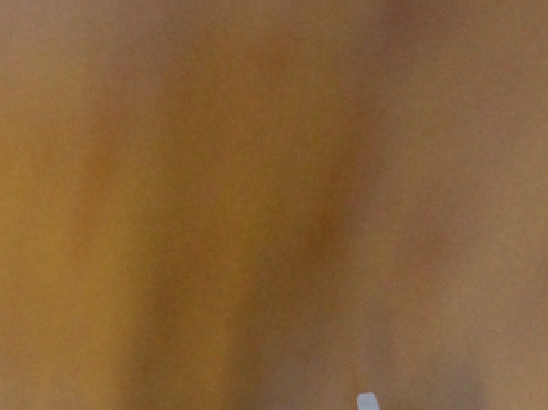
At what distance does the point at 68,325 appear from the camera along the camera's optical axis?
10.4 centimetres

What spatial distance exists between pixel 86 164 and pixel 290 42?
24mm

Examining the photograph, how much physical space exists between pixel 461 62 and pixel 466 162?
0.011 meters

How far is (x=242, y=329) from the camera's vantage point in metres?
0.106

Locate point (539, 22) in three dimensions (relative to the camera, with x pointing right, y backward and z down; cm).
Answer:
(2.6, -9.7, -1.8)

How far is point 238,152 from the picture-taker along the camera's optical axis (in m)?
0.099

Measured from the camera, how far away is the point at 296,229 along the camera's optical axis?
103 mm

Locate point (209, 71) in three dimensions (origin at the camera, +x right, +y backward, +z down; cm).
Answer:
(-0.6, -9.6, -1.3)

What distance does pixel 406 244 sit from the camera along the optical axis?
104 mm

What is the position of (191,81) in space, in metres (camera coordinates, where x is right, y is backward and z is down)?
(-0.008, -0.096, -0.012)

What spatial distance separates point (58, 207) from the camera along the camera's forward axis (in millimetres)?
100

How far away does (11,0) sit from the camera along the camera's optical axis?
92 mm

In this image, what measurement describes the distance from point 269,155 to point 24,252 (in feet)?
0.091

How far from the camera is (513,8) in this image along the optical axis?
0.097 metres

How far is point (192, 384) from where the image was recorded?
108 millimetres

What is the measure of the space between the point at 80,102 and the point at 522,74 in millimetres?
44
